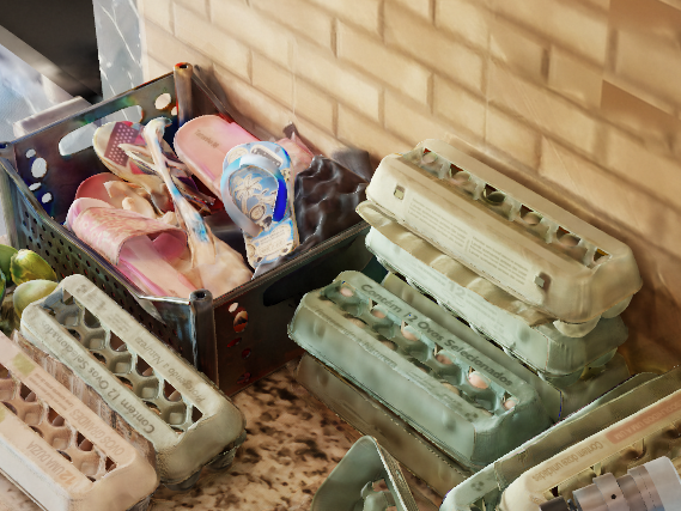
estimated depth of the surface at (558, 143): 1.74 metres
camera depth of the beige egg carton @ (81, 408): 1.80 metres
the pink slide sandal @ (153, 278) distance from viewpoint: 1.97 metres
